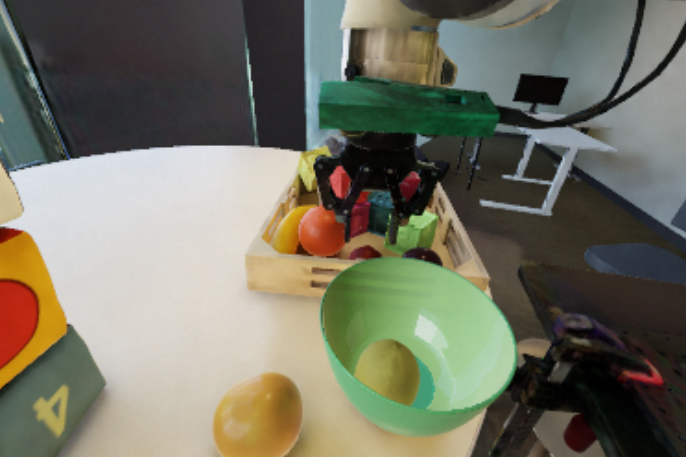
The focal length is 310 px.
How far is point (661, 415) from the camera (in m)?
0.298
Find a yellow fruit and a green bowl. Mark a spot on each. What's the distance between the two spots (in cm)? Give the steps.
Yellow fruit: at (270, 402), depth ~ 20.5 cm
Green bowl: at (393, 293), depth ~ 32.1 cm
Offset in the image plane ~ 10.9 cm
Depth offset = 32.1 - 20.5 = 11.6 cm
Straight-line distance = sqrt(offset in the image plane**2 + depth offset**2) = sqrt(10.9**2 + 11.6**2) = 15.9 cm
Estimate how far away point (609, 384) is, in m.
0.337
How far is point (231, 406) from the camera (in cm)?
20.6
